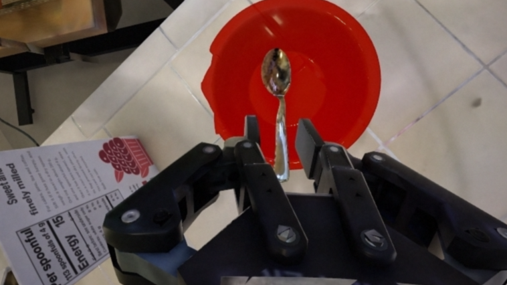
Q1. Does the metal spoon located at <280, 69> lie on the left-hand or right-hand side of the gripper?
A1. right

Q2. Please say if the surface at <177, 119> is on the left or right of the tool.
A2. left

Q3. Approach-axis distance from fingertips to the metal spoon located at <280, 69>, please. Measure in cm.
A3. 10.6 centimetres

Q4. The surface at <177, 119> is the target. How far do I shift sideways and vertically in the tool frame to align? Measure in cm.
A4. 9.3 centimetres to the left / 4.4 centimetres down

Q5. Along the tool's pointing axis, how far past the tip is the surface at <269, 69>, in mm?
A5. 107 millimetres

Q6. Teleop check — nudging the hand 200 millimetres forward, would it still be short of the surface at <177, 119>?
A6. no

